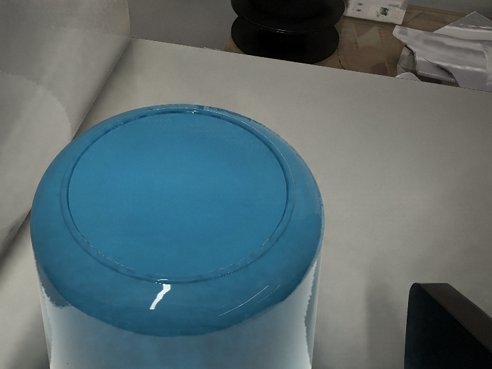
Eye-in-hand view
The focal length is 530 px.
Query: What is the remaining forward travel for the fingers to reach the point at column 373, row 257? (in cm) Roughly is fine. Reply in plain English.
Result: The along-axis distance from the fingertips to the point at column 373, row 257 works out to 8 centimeters.
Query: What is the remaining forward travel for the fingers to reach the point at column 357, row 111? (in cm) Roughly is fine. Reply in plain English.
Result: The along-axis distance from the fingertips to the point at column 357, row 111 works out to 14 centimeters.
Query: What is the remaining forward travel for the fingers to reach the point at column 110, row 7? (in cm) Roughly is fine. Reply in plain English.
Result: The along-axis distance from the fingertips to the point at column 110, row 7 works out to 15 centimeters.
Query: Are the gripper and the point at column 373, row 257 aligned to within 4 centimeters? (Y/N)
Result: N.
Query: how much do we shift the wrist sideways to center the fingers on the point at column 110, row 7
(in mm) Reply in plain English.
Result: The lateral move that lines the hand up with the point at column 110, row 7 is 41 millimeters to the left.
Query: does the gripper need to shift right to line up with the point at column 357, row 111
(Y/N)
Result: Y.
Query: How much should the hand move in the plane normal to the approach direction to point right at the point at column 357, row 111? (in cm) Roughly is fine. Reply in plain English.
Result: In the gripper's own frame, pointing the fingers straight at the point at column 357, row 111 calls for a shift of 8 centimeters to the right and 3 centimeters up.
